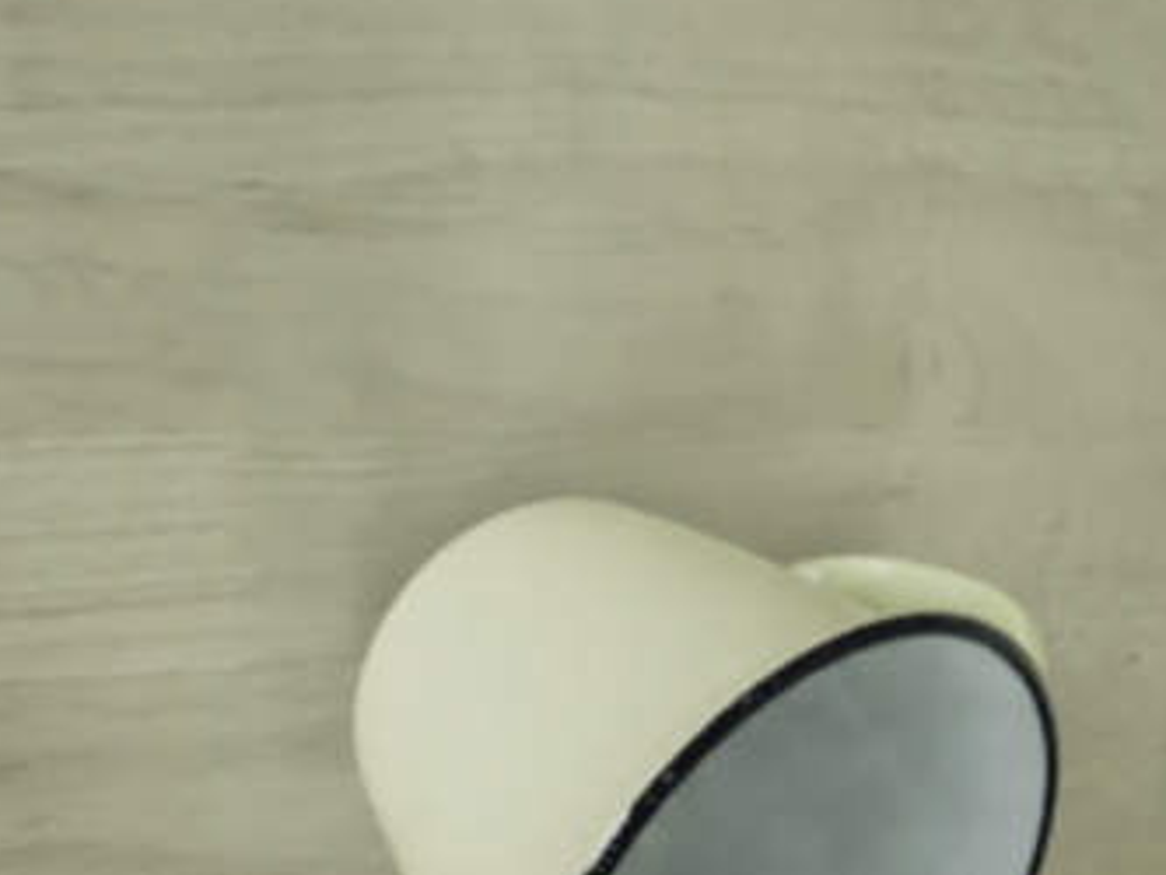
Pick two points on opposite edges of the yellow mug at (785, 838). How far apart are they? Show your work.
Real size ~ 10.5 cm
Endpoints: (385, 838), (1049, 838)
Size in the image = 1049 - 385 = 664 px
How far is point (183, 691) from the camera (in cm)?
18.1
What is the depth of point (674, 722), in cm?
9.4
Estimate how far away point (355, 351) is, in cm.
17.5
